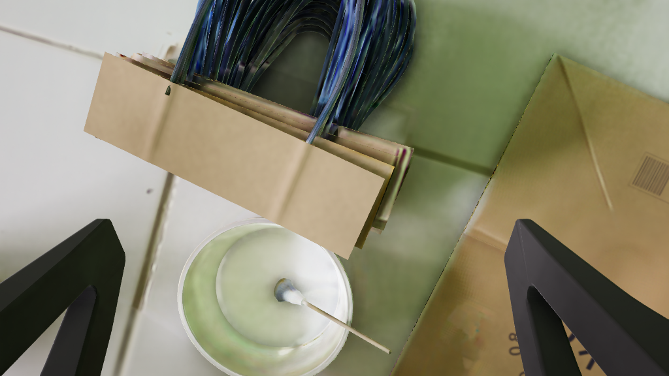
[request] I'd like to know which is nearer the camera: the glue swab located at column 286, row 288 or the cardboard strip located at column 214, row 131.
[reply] cardboard strip
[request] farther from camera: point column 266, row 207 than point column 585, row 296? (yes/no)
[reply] yes
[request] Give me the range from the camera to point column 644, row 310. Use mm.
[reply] 78
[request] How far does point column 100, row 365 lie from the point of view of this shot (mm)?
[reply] 109
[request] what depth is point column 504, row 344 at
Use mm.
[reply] 337
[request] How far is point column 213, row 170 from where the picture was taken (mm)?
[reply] 259
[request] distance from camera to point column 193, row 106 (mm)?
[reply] 255
